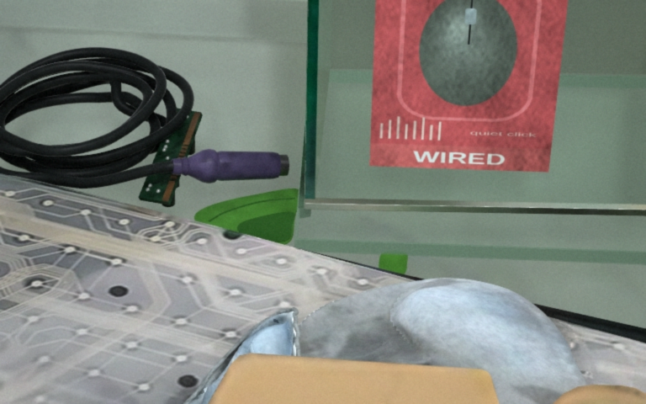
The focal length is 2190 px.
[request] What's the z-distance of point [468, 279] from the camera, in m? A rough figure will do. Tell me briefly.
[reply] Estimated at 0.75 m.
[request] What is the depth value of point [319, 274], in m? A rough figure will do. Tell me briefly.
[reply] Around 0.77 m.
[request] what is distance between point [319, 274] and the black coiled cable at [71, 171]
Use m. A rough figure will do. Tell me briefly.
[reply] approx 0.11 m
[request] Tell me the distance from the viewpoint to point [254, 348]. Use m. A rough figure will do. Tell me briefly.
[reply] Point [254, 348] sits about 0.67 m away.
